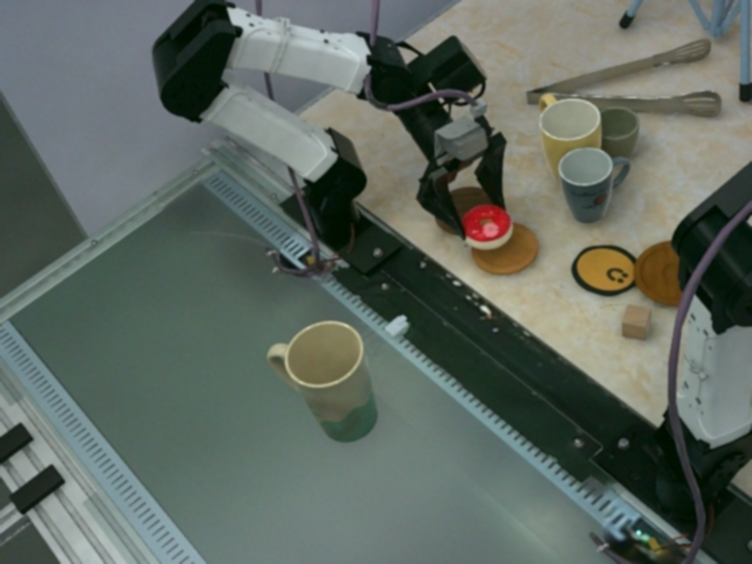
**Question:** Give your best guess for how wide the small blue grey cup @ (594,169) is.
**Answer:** The physical width of the small blue grey cup @ (594,169) comes out to 0.08 m.

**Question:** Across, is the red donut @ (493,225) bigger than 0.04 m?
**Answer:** Yep

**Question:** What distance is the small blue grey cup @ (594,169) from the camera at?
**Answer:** The camera sees the small blue grey cup @ (594,169) at a depth of 1.44 m.

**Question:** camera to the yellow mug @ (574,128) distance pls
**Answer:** Seen from the camera, the yellow mug @ (574,128) lies at a depth of 1.49 m.

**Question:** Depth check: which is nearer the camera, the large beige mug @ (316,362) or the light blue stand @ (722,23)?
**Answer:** Comparing how far the large beige mug @ (316,362) and the light blue stand @ (722,23) are from the camera, the nearer is the large beige mug.

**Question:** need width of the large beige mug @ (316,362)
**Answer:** The real width of the large beige mug @ (316,362) is roughly 0.09 m.

